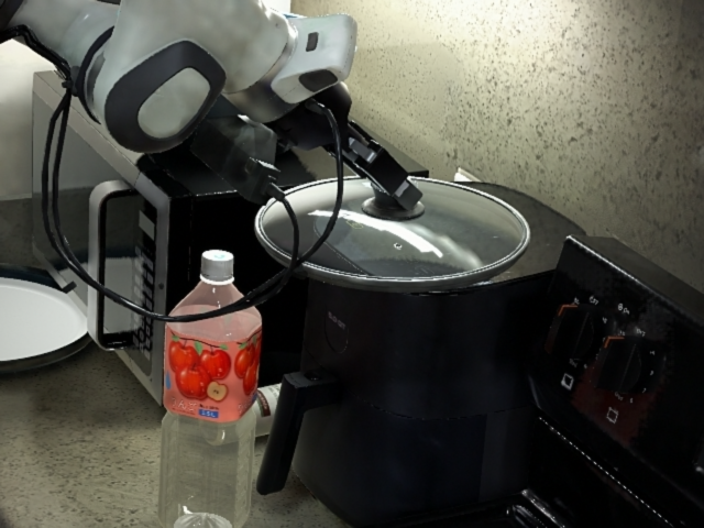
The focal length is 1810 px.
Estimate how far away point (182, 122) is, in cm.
154.2
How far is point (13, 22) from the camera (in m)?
1.569
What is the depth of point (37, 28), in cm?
158.4
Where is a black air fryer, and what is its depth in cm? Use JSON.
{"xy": [364, 442], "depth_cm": 181.8}
